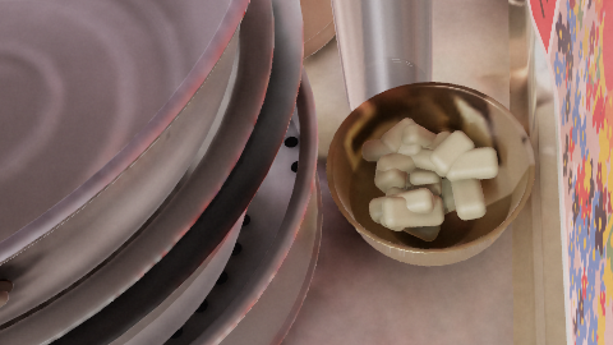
Do you think the point at (305, 284) or the point at (525, 21) is closer to the camera? Answer: The point at (305, 284) is nearer.
Do you think the point at (95, 288) or the point at (359, 215) is closer to the camera? Answer: The point at (95, 288) is nearer.
Do you think the point at (379, 325) or the point at (184, 96) is closer to the camera? Answer: The point at (184, 96) is nearer.
What's the camera's distance to the point at (520, 139)? Answer: I'd say 47.7cm.
What is the true 3D distance from the point at (305, 284) to the point at (95, 288)? Answer: It comes to 16.2cm.
How much is the distance from the point at (359, 215) to the point at (525, 21)? Answer: About 21.0cm, straight-line.
Distance of the point at (520, 139) relative to the point at (184, 96)? Answer: approx 30.9cm
